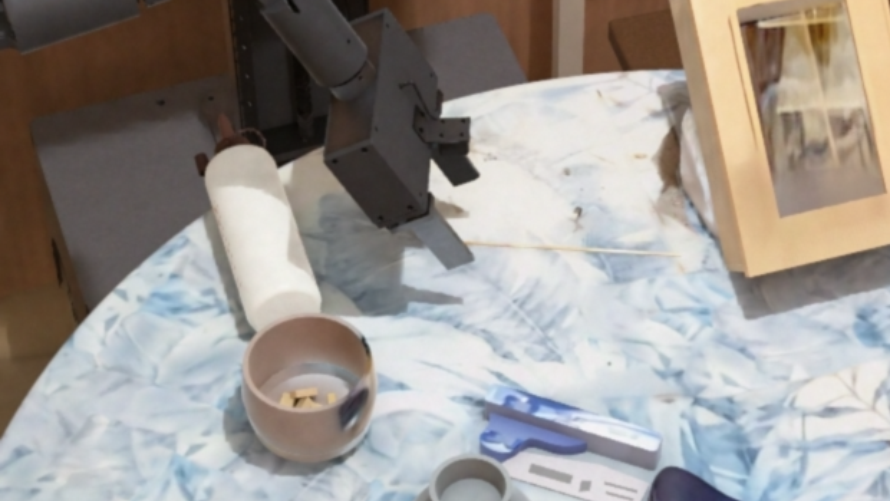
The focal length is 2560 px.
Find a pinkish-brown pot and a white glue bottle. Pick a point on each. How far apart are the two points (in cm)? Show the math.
Pinkish-brown pot: pixel (290, 353), depth ≈ 201.7 cm
White glue bottle: pixel (243, 195), depth ≈ 210.0 cm
Gap in the image plane ≈ 13.2 cm
Depth gap = 210.0 - 201.7 = 8.3 cm
Straight-line distance = √(gap in the image plane² + depth gap²) = √(13.2² + 8.3²) = 15.6 cm
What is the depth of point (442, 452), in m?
1.99
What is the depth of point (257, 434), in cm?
198.7
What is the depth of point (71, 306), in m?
2.94
